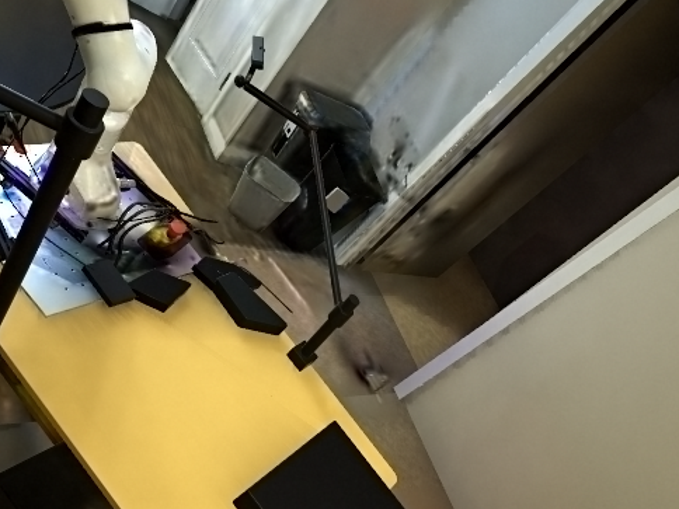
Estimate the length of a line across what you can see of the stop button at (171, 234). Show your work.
Real span: about 11.8 cm
Edge pixels: (147, 253), (185, 224)
Span in the image = sqrt((185 - 147)^2 + (253 - 224)^2) = 48 px
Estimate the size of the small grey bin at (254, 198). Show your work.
Real span: about 32.9 cm
Edge pixels: (235, 217), (281, 171)
Span in the image = sqrt((281 - 235)^2 + (217 - 171)^2) = 65 px
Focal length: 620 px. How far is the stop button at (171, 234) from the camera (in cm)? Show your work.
Distance from the camera = focal length * real span / span in the image = 620 * 11.8 / 48 = 152.4 cm
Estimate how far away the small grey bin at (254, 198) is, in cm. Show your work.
Distance from the camera = focal length * real span / span in the image = 620 * 32.9 / 65 = 313.8 cm
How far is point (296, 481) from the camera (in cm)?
136.8
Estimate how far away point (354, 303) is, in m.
1.529
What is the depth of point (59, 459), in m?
1.645
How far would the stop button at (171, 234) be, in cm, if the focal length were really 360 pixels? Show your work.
Distance from the camera = focal length * real span / span in the image = 360 * 11.8 / 48 = 88.5 cm
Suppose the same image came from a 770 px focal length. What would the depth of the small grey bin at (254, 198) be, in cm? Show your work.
Distance from the camera = focal length * real span / span in the image = 770 * 32.9 / 65 = 389.7 cm
